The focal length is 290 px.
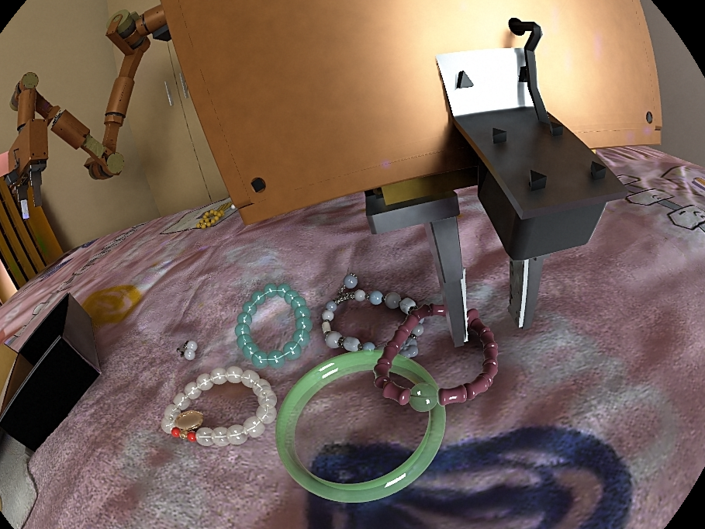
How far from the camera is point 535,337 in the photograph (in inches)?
4.74

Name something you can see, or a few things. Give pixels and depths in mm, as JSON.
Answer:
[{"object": "teal bead bracelet", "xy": [244, 343], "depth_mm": 170}, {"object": "grey bead bracelet", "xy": [361, 295], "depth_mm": 181}, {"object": "white bead bracelet", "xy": [181, 401], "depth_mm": 132}, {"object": "cardboard box", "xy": [53, 350], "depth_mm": 108}, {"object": "green jade bangle", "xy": [281, 431], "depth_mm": 107}, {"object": "dark red bead bracelet", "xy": [423, 400], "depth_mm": 95}]

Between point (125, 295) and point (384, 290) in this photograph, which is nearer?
point (384, 290)

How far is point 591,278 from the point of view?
5.47 inches

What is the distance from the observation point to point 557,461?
0.07 meters

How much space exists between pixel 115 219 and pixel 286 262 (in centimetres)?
143.7

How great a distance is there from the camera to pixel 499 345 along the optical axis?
0.415 ft

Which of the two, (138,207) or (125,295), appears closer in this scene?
(125,295)

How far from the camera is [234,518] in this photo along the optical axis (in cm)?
7.8

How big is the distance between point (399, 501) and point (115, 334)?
27.8cm

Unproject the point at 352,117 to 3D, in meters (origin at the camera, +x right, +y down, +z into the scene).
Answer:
(0.000, -0.036, 0.064)

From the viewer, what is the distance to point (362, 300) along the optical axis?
18.3 cm

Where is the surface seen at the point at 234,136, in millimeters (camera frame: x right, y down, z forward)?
(-31, -35, 67)

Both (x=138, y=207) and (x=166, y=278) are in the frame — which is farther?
(x=138, y=207)

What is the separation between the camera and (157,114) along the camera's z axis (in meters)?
1.10

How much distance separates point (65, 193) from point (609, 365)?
1576mm

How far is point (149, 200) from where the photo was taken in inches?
52.61

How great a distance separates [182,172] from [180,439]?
5.018 feet
